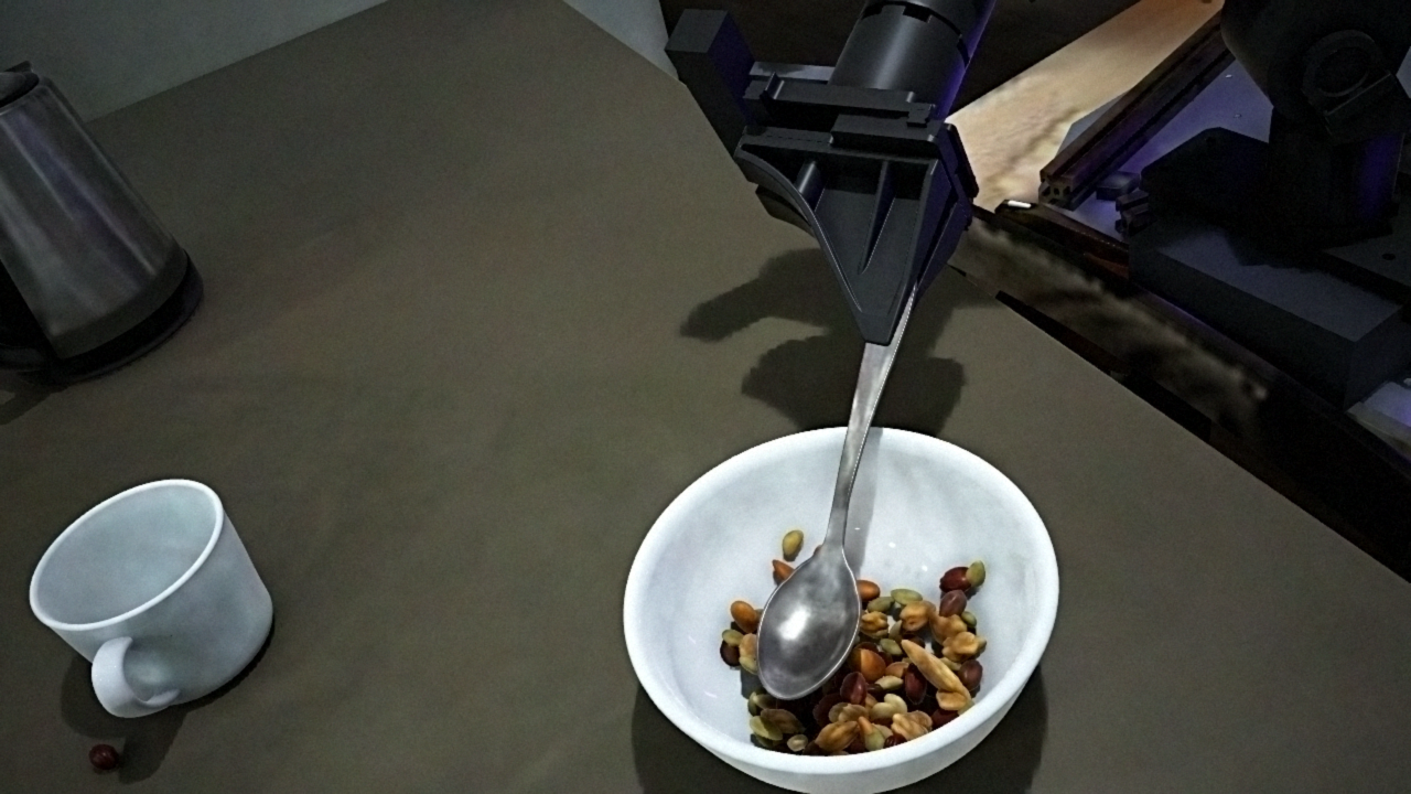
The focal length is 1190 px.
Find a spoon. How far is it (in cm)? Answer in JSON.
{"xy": [810, 637], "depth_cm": 46.1}
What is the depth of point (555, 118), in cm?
95.1
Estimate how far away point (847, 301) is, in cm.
50.6
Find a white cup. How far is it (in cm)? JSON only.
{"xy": [179, 553], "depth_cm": 60.2}
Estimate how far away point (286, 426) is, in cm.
71.8
